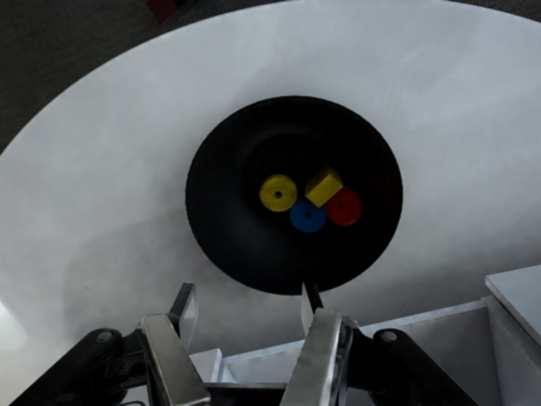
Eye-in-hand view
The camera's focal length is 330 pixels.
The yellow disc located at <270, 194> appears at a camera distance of 32.0 centimeters.
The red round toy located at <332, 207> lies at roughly 31.8 centimeters from the camera.
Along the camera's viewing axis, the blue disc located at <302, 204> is 32.3 centimeters out.
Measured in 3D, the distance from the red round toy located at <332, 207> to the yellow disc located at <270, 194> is 6.0 centimeters.
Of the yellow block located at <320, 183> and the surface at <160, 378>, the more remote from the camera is the yellow block located at <320, 183>.
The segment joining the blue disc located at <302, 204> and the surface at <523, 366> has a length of 20.6 centimeters.
